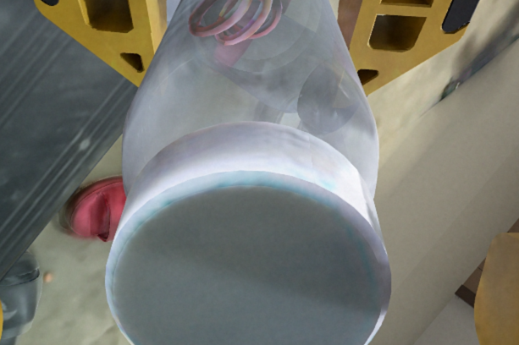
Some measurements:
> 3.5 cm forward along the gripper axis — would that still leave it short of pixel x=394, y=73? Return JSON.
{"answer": true}
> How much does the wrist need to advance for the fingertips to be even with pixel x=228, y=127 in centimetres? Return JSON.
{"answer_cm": 0.9}
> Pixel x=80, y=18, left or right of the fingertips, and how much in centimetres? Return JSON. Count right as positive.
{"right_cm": -3.9}
